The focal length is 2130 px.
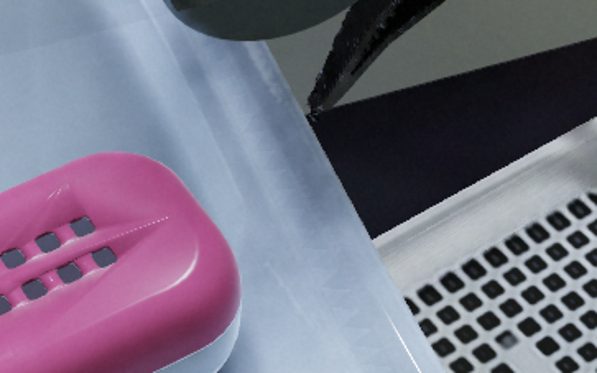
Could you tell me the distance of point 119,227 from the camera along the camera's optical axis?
654mm

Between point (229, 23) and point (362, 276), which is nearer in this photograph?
point (229, 23)

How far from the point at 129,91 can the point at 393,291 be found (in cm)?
15.8

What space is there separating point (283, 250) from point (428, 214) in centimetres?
33.4

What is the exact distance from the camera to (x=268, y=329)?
0.690 meters

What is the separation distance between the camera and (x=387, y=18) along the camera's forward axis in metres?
0.687

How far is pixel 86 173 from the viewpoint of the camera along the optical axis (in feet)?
2.192

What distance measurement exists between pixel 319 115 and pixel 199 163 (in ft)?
1.264

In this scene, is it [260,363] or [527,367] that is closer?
[260,363]

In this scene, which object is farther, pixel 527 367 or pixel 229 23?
pixel 527 367

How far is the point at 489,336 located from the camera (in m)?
1.030

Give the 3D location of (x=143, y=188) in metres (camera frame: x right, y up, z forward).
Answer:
(-0.048, -0.001, 0.664)

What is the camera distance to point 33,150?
824mm

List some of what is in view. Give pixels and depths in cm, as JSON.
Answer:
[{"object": "pink soap case tray", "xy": [180, 303], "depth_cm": 63.7}]

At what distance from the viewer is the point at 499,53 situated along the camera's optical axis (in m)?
1.851

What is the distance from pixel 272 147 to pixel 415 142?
0.402 m

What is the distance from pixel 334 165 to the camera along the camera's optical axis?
3.633 ft

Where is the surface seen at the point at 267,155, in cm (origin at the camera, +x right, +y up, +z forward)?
(-1.1, 1.1, 72.6)
